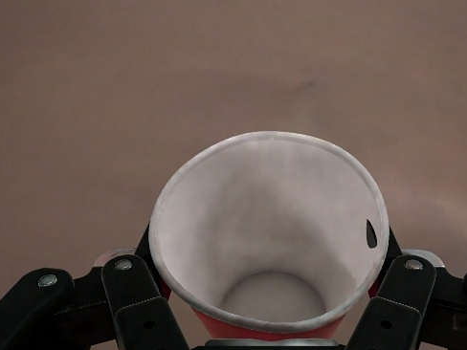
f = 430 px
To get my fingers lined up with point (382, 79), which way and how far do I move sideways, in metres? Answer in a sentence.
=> Laterally, point (382, 79) lies away from the gripper tips by 0.10 metres to the right.
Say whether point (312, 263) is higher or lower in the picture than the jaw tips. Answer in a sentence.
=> In the picture, point (312, 263) appears lower than the jaw tips.
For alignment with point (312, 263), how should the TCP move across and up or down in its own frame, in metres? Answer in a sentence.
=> The sideways and vertical offset from the gripper's axis to point (312, 263) is 0.02 metres to the right and 0.04 metres down.
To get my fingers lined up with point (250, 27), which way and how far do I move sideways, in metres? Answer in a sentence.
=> Laterally, point (250, 27) lies away from the gripper tips by 0.02 metres to the left.
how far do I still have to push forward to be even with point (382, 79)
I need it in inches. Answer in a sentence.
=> In the pointing direction, the distance still to close between the jaws and point (382, 79) is 10 inches.
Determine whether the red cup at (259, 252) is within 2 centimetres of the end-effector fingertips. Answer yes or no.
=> no
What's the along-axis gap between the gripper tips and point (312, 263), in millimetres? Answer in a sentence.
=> Point (312, 263) lies ahead of the gripper tips, along the gripper axis, by 15 millimetres.
